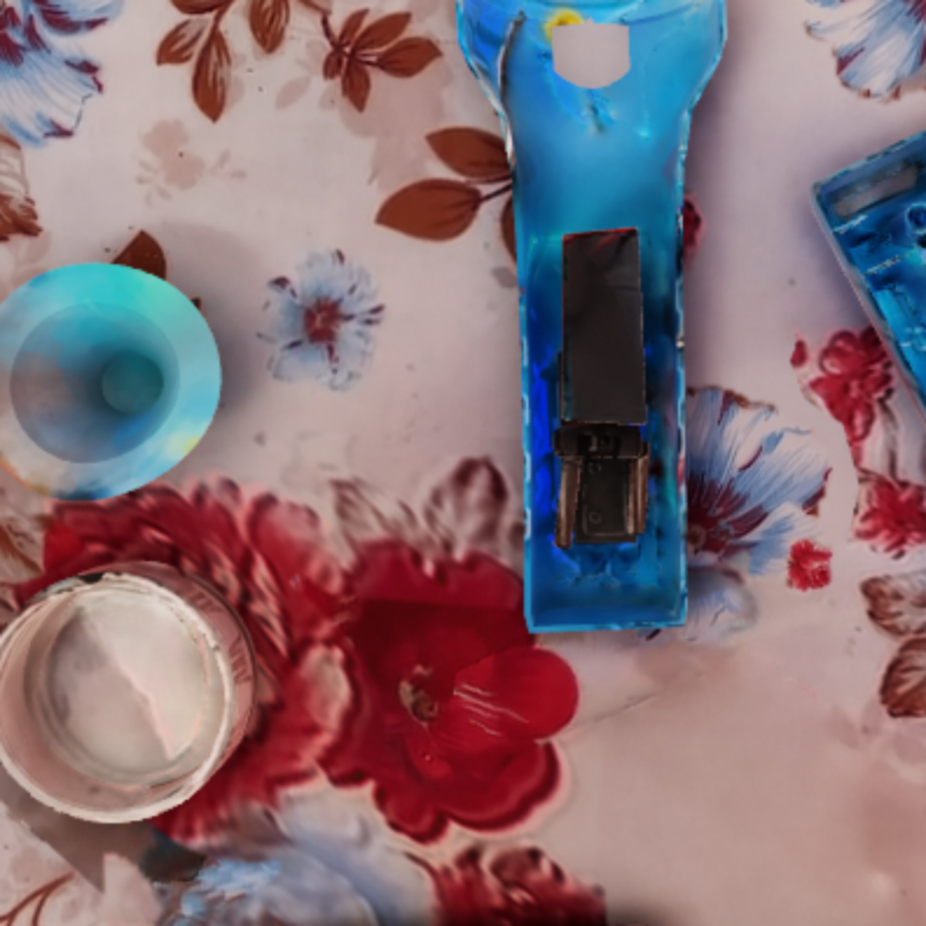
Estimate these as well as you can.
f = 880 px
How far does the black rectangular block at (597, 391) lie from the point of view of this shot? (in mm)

193

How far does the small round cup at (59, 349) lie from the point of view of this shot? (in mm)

208

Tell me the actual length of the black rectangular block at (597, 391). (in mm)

42

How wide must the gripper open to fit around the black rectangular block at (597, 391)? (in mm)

18

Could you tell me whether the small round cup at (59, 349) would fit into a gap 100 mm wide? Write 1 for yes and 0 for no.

1

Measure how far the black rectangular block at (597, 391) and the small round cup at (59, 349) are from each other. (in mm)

128

